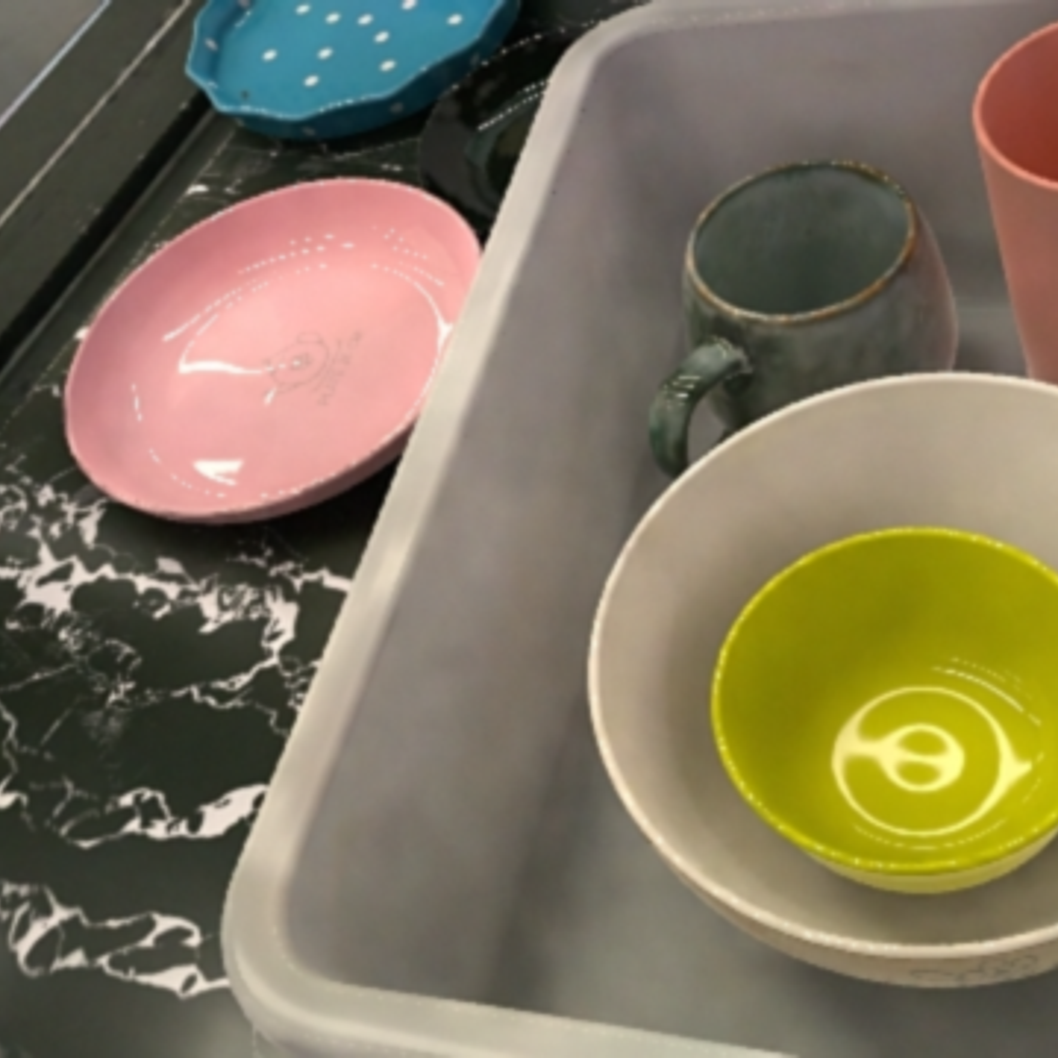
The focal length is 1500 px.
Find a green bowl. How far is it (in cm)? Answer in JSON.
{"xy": [924, 709], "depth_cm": 46.9}
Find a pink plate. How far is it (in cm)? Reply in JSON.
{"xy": [360, 321], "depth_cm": 68.4}
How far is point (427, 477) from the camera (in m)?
0.443
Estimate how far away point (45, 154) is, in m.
0.845
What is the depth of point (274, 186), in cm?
77.5
